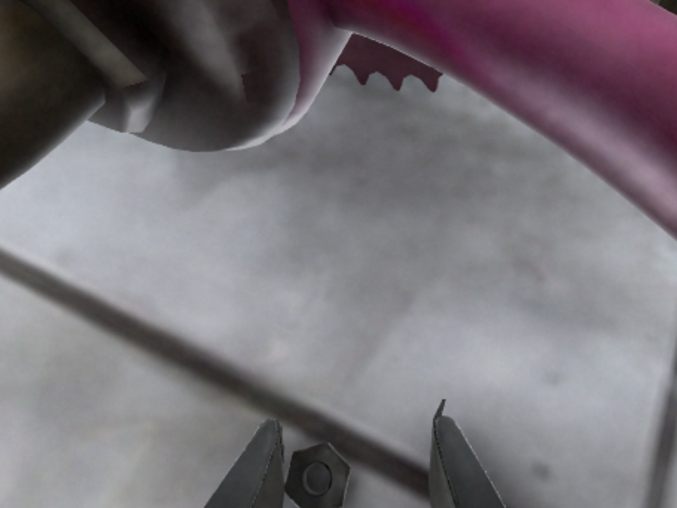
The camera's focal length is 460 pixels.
If I drew a straight line from the metal nut at pixel column 320, row 455 to the surface at column 328, row 324, how long would it be?
A. 3.5 in
B. 5.7 in
C. 1.3 in
D. 2.2 in
C. 1.3 in
Which is the far one, the metal nut at pixel column 320, row 455 or the surface at column 344, row 261?
A. the surface at column 344, row 261
B. the metal nut at pixel column 320, row 455
A. the surface at column 344, row 261
Does the camera see the surface at column 555, row 461 from a shorter distance than the surface at column 631, row 251?
A. No
B. Yes
B. Yes
